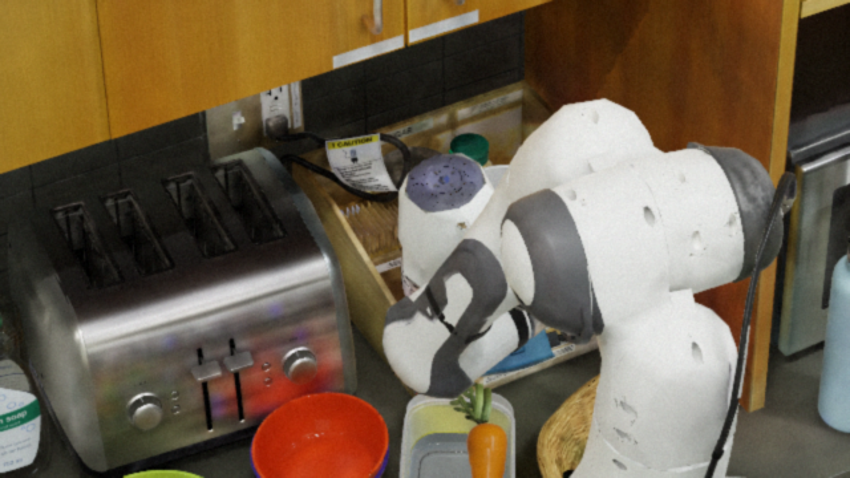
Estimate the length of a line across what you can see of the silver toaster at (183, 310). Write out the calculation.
True span ≈ 29.3 cm
Edges: (147, 178), (220, 446)
Apparent span = √((220 − 147)² + (446 − 178)²) = 278 px
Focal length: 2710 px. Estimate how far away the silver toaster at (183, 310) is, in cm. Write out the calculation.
Distance = focal length × true span / apparent span = 2710 × 29.3 / 278 = 285.6 cm
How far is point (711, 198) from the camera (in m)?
2.02
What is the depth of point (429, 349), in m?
2.35
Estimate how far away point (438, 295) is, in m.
2.29
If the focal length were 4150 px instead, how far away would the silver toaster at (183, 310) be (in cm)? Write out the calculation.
Distance = focal length × true span / apparent span = 4150 × 29.3 / 278 = 437.4 cm
